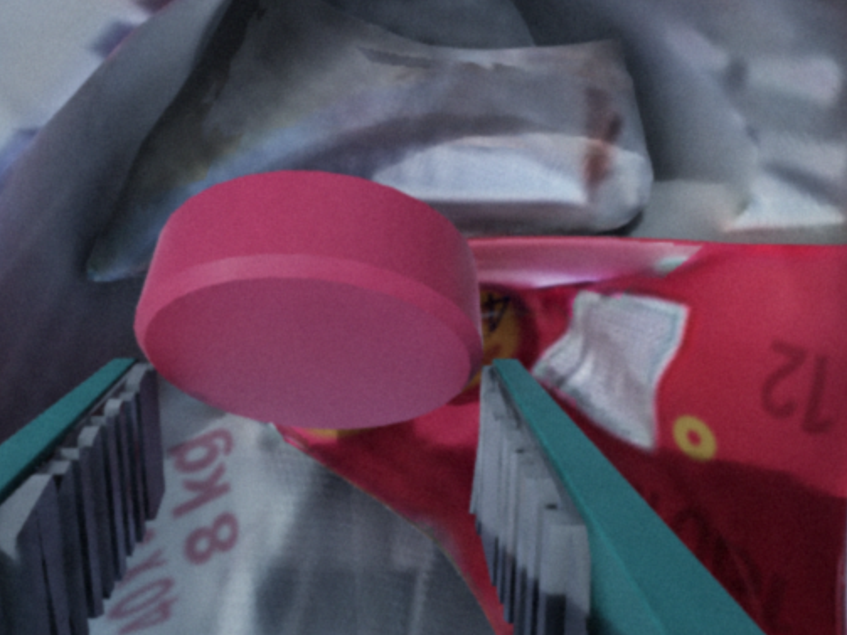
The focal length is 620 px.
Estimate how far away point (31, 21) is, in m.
0.07
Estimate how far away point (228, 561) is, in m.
0.18
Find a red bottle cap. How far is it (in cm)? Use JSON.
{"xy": [221, 310], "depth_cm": 8.2}
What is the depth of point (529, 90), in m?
0.17
